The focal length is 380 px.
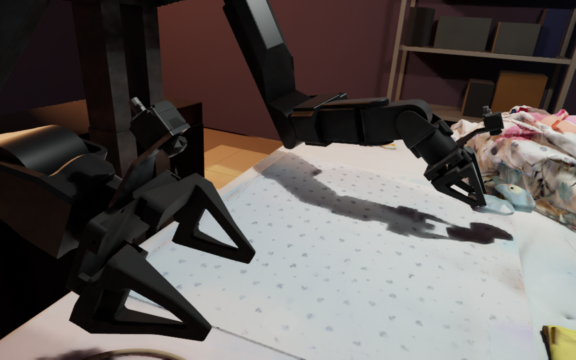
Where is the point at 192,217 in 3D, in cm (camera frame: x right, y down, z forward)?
(-8.5, 3.3, 34.1)

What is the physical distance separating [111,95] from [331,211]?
1.504 ft

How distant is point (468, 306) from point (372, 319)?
0.442ft

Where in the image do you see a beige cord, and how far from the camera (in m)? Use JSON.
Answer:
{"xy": [99, 356], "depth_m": 0.392}

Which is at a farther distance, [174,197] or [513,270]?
[513,270]

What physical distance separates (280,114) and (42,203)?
0.624 metres

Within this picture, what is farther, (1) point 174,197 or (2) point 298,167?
(2) point 298,167

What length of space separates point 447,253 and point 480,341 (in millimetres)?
182

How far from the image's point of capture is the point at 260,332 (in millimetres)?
438

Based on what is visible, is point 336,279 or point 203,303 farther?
point 336,279

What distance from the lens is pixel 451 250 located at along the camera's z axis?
0.622m

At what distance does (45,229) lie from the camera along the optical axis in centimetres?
26.9

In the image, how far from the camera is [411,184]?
2.835 ft

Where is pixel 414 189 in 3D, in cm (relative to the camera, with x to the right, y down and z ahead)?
(27.7, 2.0, 84.1)

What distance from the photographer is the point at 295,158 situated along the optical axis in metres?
0.982

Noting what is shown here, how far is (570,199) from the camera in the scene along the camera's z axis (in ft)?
2.356

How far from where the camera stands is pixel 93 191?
27.2cm

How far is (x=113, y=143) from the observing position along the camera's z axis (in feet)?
2.421

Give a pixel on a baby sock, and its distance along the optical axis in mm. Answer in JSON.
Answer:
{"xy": [505, 199], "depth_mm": 639}
